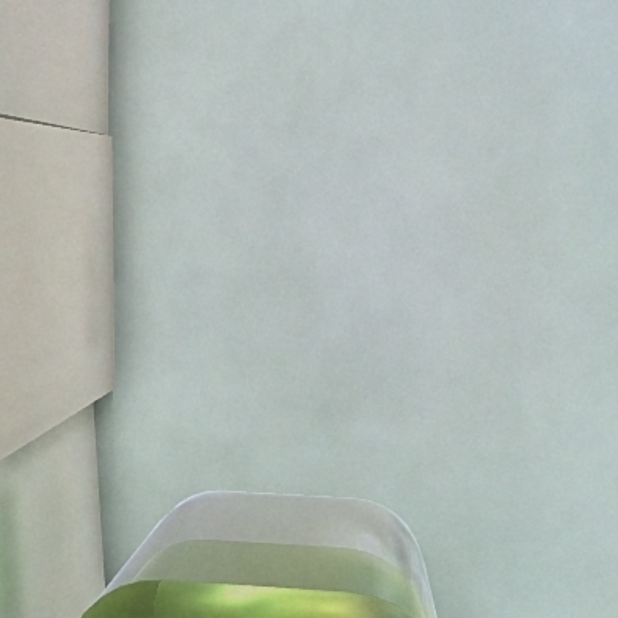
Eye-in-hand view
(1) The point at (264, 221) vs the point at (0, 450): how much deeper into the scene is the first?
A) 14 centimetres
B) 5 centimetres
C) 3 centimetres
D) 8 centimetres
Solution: C
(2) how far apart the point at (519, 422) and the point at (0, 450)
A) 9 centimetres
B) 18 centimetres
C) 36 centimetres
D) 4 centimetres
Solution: A
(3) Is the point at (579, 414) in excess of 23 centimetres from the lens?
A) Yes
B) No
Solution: B
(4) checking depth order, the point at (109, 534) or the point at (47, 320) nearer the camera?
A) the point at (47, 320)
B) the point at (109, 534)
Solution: A
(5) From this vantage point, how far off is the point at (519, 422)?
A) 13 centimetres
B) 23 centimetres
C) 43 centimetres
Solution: A
